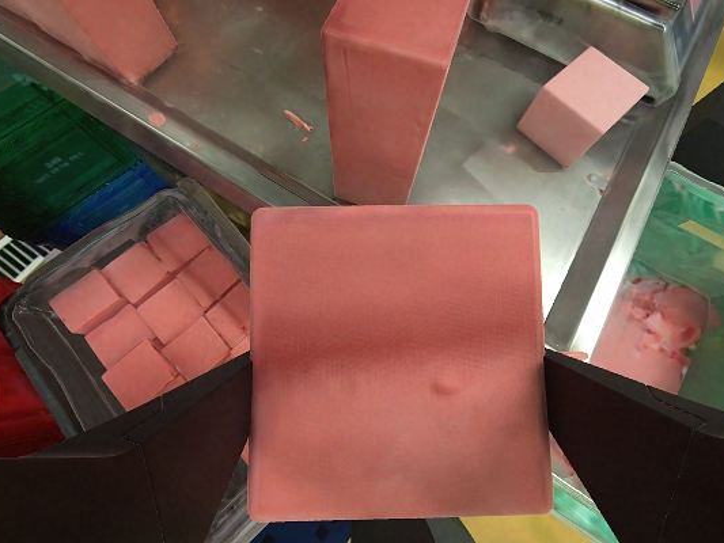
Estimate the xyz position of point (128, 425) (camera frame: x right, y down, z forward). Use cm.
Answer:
(-4.2, 2.8, 5.9)

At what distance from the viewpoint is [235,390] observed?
3.23 inches

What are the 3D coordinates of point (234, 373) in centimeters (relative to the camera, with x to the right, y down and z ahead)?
(-3.2, 2.6, 8.2)

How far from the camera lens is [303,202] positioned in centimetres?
36.9

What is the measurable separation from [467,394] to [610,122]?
1.370ft

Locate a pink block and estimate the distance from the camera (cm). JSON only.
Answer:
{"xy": [379, 379], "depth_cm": 8.9}

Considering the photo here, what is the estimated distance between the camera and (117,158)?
1023 mm

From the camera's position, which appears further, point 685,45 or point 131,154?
point 131,154

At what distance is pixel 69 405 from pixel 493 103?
2.537 feet

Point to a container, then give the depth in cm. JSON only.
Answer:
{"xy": [90, 406], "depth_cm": 50.4}

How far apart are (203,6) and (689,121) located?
0.847m

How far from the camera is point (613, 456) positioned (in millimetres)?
68

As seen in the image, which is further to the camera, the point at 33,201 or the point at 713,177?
the point at 33,201

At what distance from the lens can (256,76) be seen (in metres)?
0.446

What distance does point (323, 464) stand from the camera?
0.088 m

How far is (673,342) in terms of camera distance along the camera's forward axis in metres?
0.583

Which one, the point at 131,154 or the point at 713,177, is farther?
the point at 131,154

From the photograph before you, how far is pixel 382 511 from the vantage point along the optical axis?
3.41 inches

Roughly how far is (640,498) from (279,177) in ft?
1.297
